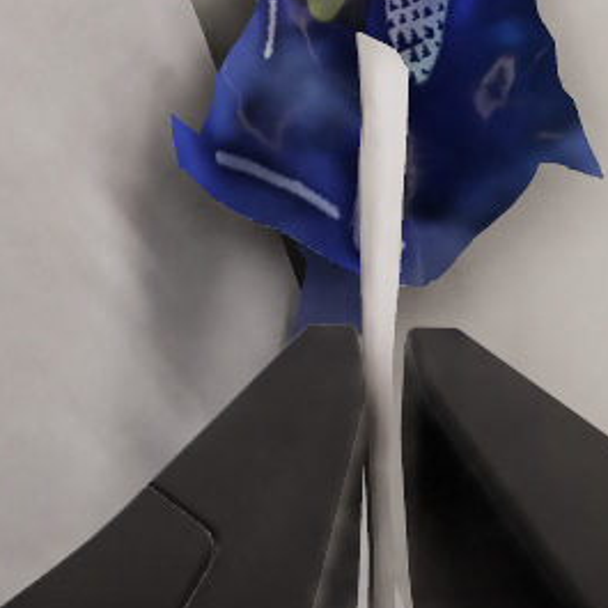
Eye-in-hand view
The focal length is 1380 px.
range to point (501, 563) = 7.7 cm
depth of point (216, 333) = 15.1 cm
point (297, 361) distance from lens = 9.8 cm
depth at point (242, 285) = 15.1 cm
